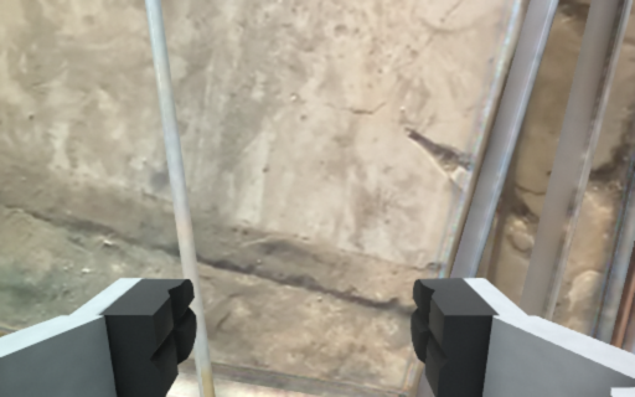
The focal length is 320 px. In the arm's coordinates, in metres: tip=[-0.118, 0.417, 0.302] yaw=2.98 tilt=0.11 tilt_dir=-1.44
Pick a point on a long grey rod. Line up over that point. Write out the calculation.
Long grey rod: pixel (170, 117)
Where the gripper would land: (321, 199)
Gap right in the picture ≈ -0.116 m
Gap up in the picture ≈ 0.069 m
Picture right, in the arm's axes = (cos(yaw), sin(yaw)) = (cos(2.98), sin(2.98)) = (-0.987, 0.161)
Picture up, in the arm's axes = (-sin(yaw), cos(yaw)) = (-0.161, -0.987)
Move = gap right × picture right + gap up × picture up = -0.116 × (-0.987, 0.161) + 0.069 × (-0.161, -0.987) = (0.103, -0.087) m
Goal = tip + move = (-0.118, 0.417) + (0.103, -0.087) = (-0.015, 0.330) m
Distance to move = √(0.103² + (-0.087)²) = 0.135 m
Lined up before moving (within 0.02 m)? 0.135 ≥ 0.02, so no
